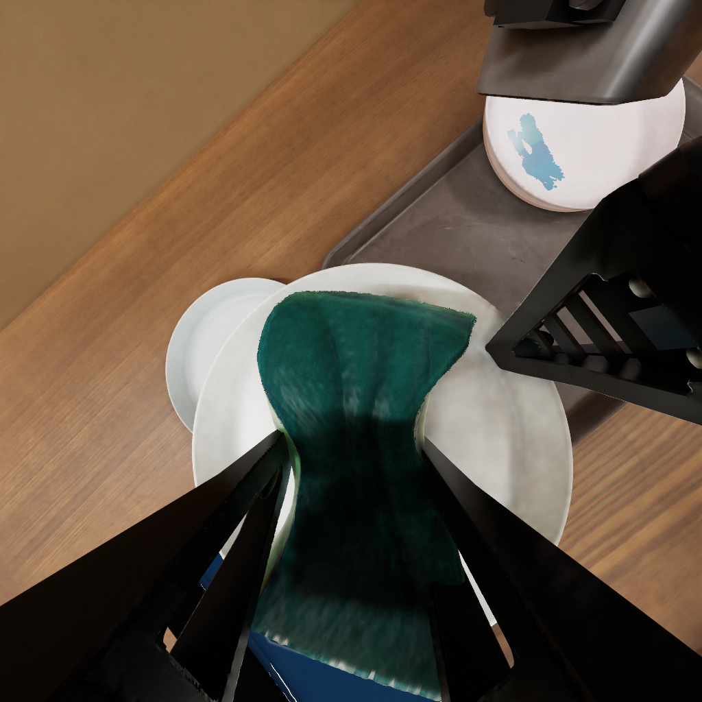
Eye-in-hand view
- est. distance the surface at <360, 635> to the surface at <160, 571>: 0.068 m
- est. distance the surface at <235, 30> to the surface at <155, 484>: 0.499 m
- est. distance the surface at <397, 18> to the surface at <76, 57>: 0.338 m
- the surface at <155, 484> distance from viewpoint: 0.257 m
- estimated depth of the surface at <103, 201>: 0.261 m
